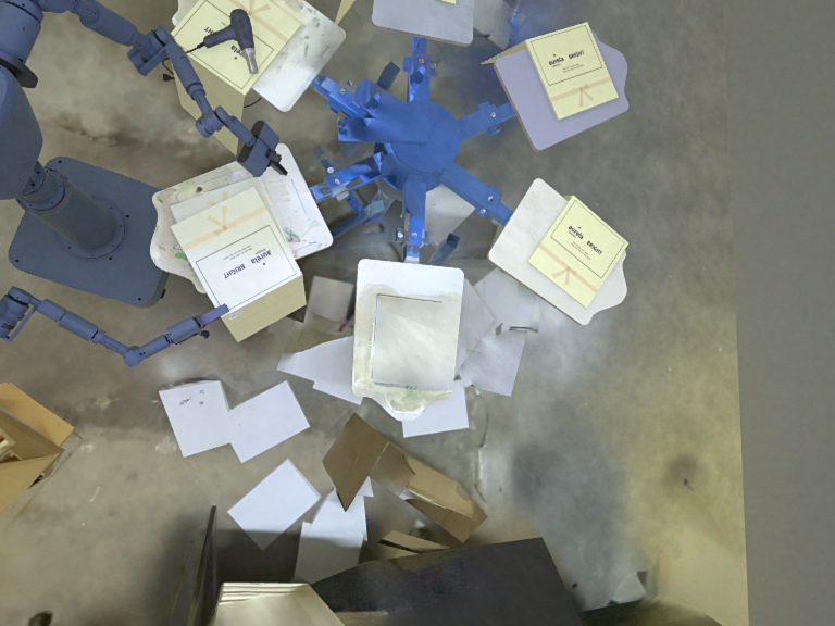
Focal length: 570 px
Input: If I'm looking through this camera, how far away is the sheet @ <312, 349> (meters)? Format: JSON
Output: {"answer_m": 2.83}
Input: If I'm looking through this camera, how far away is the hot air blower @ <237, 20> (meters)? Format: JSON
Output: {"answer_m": 1.88}
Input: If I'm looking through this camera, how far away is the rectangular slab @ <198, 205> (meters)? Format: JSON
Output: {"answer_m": 1.86}
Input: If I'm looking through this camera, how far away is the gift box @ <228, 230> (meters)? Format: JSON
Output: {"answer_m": 1.86}
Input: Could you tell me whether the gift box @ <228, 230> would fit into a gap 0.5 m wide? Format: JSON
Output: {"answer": true}
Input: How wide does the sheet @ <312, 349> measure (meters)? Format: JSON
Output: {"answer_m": 0.27}
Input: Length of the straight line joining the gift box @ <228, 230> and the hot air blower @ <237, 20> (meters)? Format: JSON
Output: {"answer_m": 0.70}
